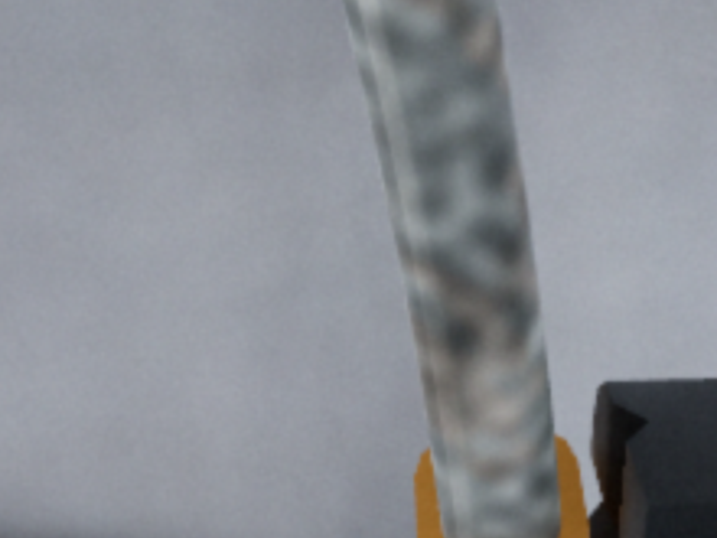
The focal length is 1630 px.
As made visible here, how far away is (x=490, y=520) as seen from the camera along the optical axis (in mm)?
83

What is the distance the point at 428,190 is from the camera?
0.072 meters

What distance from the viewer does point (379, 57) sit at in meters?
0.068

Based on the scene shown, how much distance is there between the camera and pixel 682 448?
83 mm

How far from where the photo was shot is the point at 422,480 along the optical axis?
0.091m

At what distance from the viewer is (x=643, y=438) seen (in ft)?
0.277

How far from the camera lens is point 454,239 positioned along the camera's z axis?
0.073 meters
